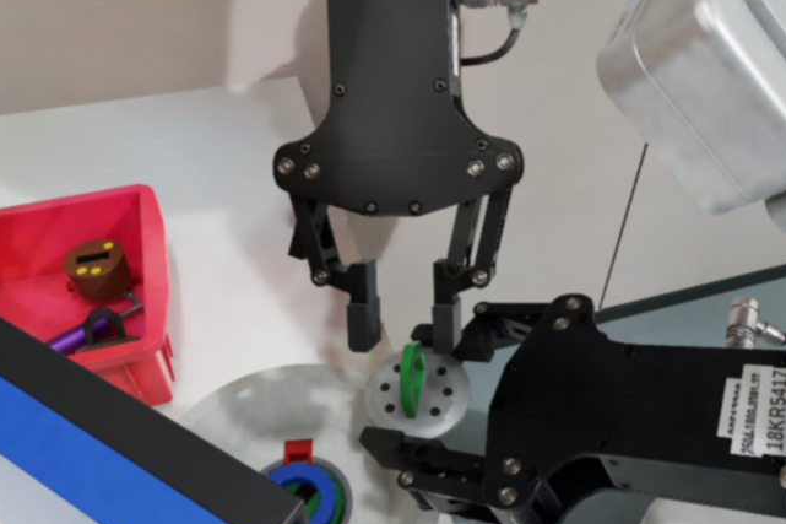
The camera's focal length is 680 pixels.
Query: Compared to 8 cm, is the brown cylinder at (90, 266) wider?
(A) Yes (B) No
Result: (B) No
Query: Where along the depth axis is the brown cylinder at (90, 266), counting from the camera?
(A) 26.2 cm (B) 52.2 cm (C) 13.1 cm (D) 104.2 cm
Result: (B) 52.2 cm
